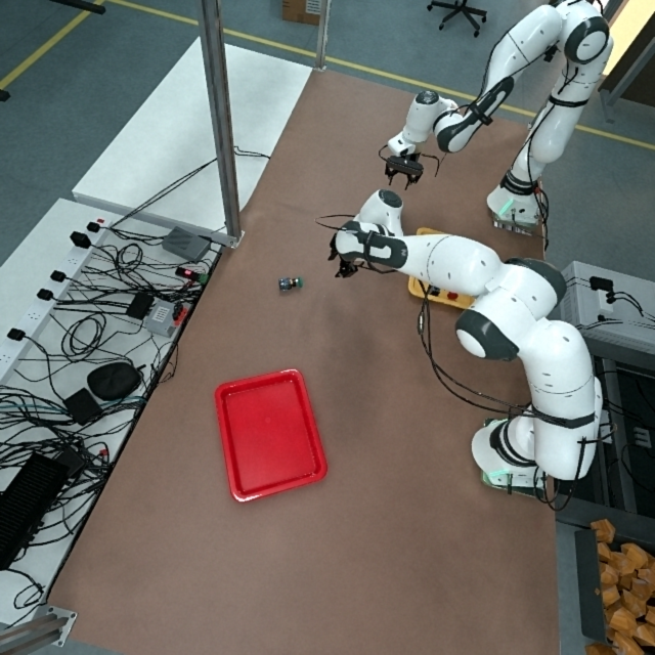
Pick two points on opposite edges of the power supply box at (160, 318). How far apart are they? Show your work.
Real span ≈ 10.6 cm
Edge pixels: (156, 334), (166, 302)
Span in pixels = √((166 - 156)² + (334 - 302)²) = 34 px
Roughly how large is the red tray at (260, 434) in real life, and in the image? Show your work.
Real span ≈ 33.0 cm
Edge pixels: (253, 376), (282, 492)
Span in pixels = √((282 - 253)² + (492 - 376)²) = 120 px
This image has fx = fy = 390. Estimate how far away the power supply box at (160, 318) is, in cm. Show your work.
Depth = focal length · real span / span in pixels = 390 · 10.6 / 34 = 121.6 cm
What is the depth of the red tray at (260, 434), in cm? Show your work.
Depth = focal length · real span / span in pixels = 390 · 33.0 / 120 = 107.2 cm
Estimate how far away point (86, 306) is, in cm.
124.1
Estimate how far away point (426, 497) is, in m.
1.094
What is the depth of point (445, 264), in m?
0.737
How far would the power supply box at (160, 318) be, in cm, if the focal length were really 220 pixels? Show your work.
Depth = focal length · real span / span in pixels = 220 · 10.6 / 34 = 68.6 cm
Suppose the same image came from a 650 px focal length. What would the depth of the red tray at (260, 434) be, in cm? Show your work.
Depth = focal length · real span / span in pixels = 650 · 33.0 / 120 = 178.8 cm
